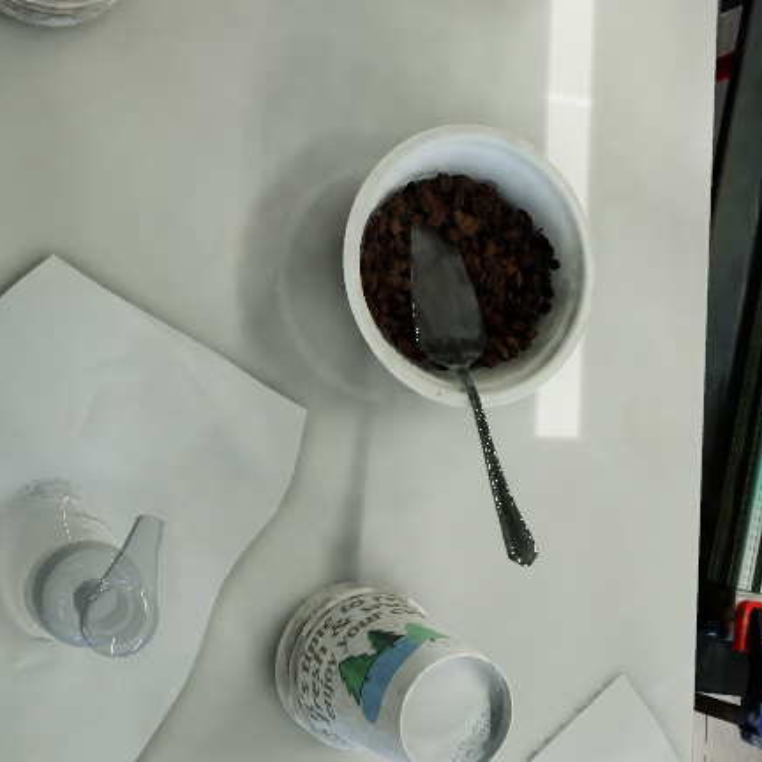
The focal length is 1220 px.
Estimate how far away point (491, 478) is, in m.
0.649
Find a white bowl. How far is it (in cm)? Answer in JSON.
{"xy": [515, 177], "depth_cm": 70.0}
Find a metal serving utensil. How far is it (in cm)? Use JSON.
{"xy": [455, 313], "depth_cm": 69.0}
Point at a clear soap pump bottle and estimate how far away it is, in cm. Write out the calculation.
Position in the image: (29, 514)
Edge pixels: (5, 609), (84, 497)
Size in the image = √((84 - 5)² + (609 - 497)²) = 137 px
Physical size ≈ 6.4 cm
Depth = focal length × physical size / size in the image = 1220 × 6.4 / 137 = 57.0 cm
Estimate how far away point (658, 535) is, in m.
0.799
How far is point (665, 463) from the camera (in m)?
0.802
